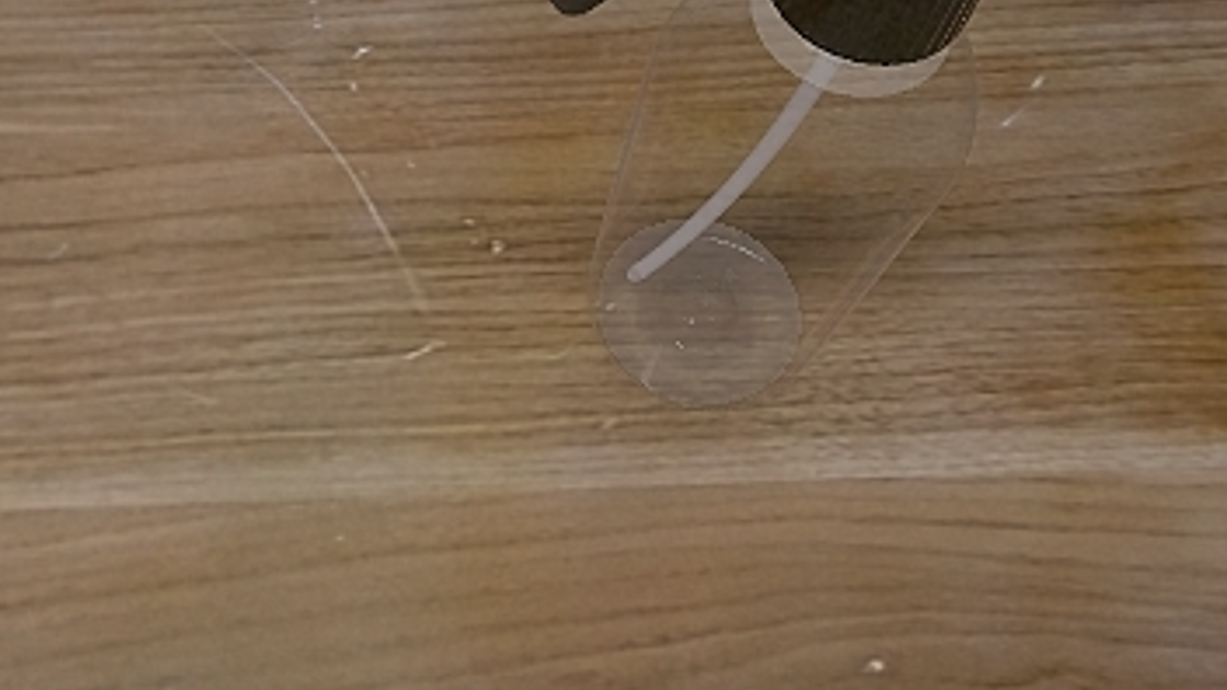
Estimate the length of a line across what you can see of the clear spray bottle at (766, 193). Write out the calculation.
True size ~ 5.3 cm
Endpoints: (627, 134), (898, 250)
Apparent size = sqrt((898 - 627)**2 + (250 - 134)**2) = 295 px
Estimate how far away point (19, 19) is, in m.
0.323
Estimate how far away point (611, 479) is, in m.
0.272
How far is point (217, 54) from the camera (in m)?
0.320
